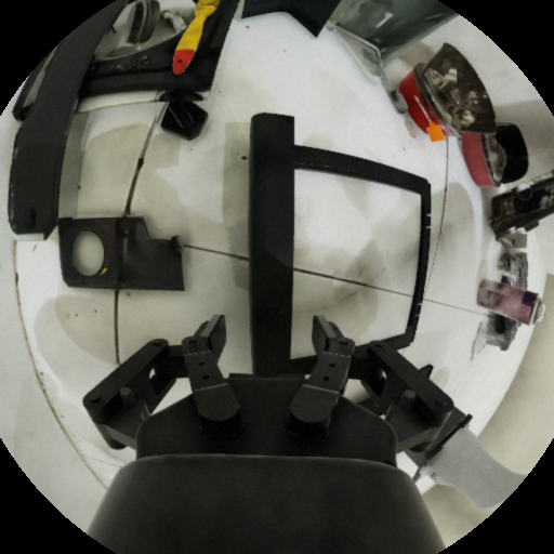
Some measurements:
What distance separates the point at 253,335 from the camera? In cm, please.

16.6 cm.

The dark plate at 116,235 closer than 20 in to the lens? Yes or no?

Yes.

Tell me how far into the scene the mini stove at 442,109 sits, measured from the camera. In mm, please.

177 mm.

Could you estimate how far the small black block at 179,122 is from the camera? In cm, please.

14.8 cm.

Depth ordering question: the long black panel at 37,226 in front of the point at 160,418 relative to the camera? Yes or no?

No.

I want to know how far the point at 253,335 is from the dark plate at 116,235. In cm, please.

15.5 cm.

